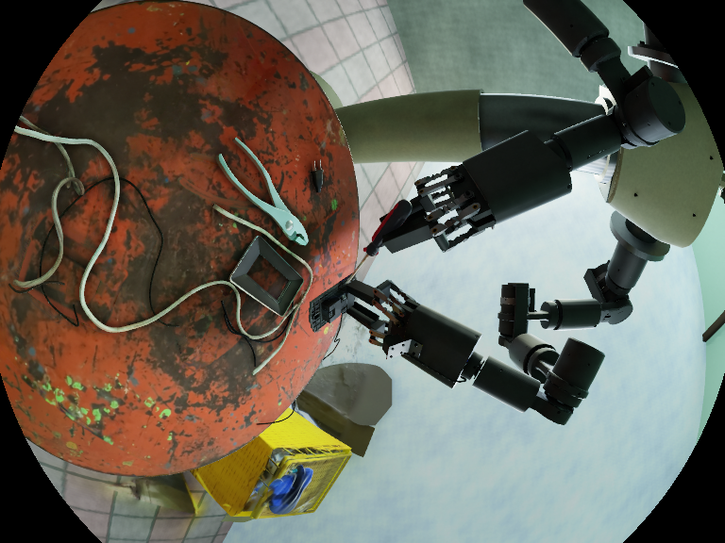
The slip joint pliers located at x=292, y=227 appear at a camera distance of thirty-seven centimetres.
The distance separating the long cream cord located at x=117, y=183 and the slip joint pliers located at x=292, y=227 is roughly twenty-five centimetres.
Judging by eye, the long cream cord located at x=117, y=183 is seventeen centimetres from the camera.
